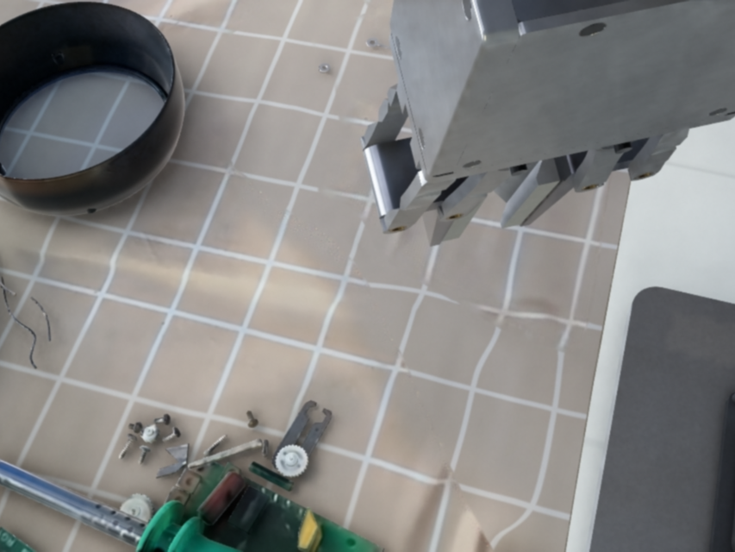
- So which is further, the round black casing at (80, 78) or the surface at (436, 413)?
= round black casing at (80, 78)
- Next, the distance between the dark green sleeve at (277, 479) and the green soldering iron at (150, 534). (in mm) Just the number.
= 65
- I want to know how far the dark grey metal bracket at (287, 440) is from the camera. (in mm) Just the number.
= 452
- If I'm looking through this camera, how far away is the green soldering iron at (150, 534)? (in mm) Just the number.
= 406
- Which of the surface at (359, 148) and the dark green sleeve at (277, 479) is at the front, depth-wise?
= dark green sleeve at (277, 479)
